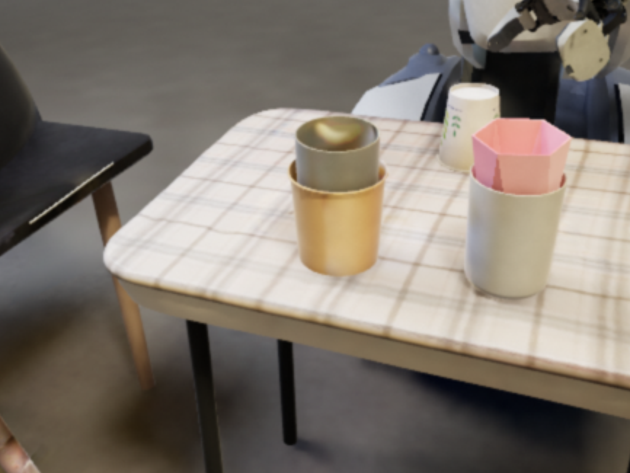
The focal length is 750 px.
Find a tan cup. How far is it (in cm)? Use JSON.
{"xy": [339, 235], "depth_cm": 64.5}
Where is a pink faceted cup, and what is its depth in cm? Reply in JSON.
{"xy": [525, 146], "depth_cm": 61.7}
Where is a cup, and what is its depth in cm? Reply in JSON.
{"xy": [514, 251], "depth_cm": 59.1}
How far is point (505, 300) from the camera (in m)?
0.622
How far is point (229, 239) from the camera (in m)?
0.738
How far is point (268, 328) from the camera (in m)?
0.666
